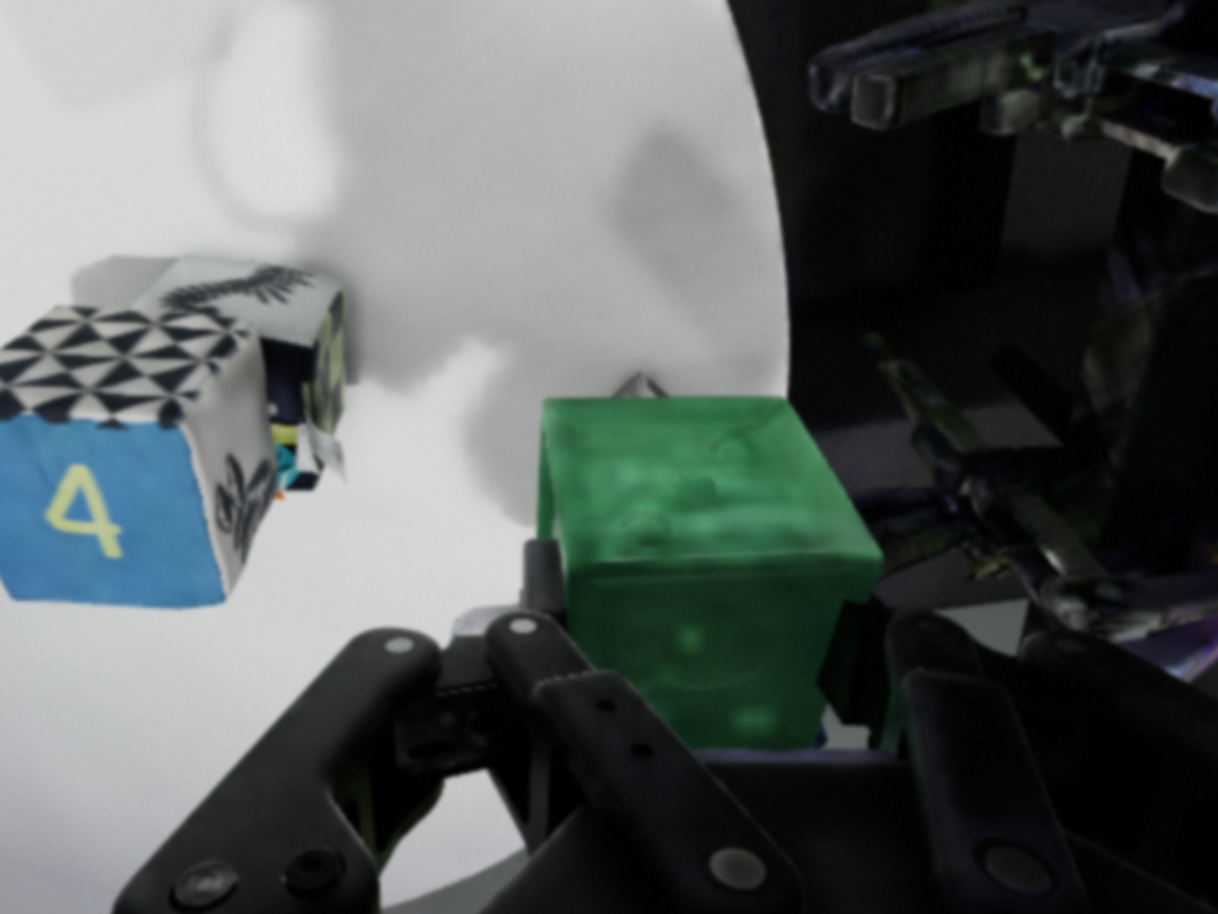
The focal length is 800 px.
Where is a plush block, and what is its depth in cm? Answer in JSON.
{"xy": [74, 415], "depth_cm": 23.7}
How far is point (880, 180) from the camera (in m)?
1.050
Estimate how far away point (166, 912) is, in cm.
7.1
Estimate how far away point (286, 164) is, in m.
0.347
